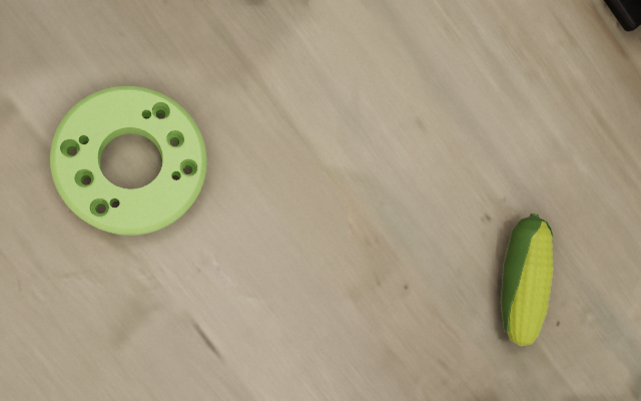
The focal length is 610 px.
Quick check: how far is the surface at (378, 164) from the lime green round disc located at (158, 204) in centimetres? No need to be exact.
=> 15 cm
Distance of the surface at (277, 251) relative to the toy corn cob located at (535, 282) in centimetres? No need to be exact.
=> 18 cm
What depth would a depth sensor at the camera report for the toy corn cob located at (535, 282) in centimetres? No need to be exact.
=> 41 cm
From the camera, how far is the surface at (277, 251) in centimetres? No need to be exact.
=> 40 cm
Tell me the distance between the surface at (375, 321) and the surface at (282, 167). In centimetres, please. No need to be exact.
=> 12 cm
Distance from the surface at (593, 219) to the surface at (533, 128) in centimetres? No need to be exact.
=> 9 cm
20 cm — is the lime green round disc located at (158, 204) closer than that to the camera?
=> No
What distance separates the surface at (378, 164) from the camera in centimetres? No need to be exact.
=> 43 cm
